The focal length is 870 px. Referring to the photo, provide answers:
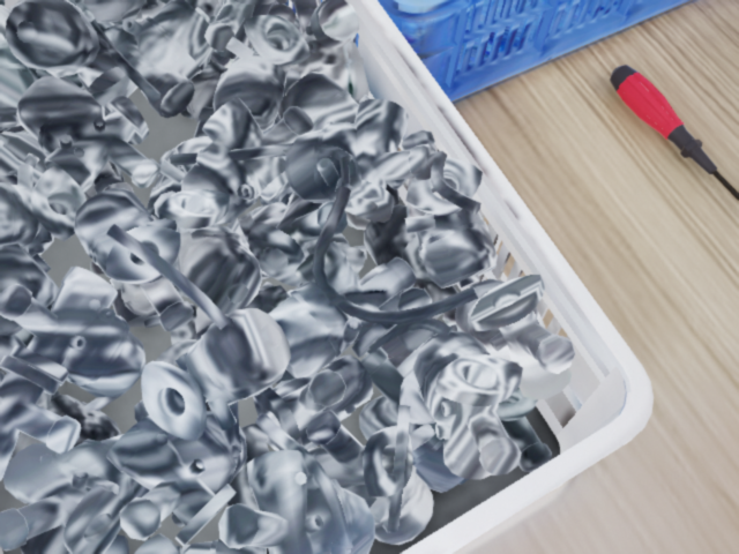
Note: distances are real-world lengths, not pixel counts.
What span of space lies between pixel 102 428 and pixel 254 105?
247 millimetres

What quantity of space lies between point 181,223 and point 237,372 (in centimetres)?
12.9

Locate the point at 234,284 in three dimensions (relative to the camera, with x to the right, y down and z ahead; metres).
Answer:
(-0.087, 0.005, 0.562)

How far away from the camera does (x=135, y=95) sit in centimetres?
75.2

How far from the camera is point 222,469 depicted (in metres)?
0.51

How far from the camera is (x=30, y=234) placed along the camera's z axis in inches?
22.87

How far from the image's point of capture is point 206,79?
27.13 inches

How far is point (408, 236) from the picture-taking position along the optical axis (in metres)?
0.62

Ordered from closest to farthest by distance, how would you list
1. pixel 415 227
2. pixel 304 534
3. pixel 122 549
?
pixel 304 534 → pixel 122 549 → pixel 415 227

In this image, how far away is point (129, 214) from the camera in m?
0.56

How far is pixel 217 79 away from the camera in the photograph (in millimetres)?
689

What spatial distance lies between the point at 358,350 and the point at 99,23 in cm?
32.6

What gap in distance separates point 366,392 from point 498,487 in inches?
4.65

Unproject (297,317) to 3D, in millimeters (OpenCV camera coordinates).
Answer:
(-44, 25, 531)

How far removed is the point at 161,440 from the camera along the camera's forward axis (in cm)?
49.6

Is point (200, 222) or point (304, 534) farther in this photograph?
point (200, 222)

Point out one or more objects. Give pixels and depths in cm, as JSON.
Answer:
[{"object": "grey metal component", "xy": [72, 49], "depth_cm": 58.8}]

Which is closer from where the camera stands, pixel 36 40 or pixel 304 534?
pixel 304 534
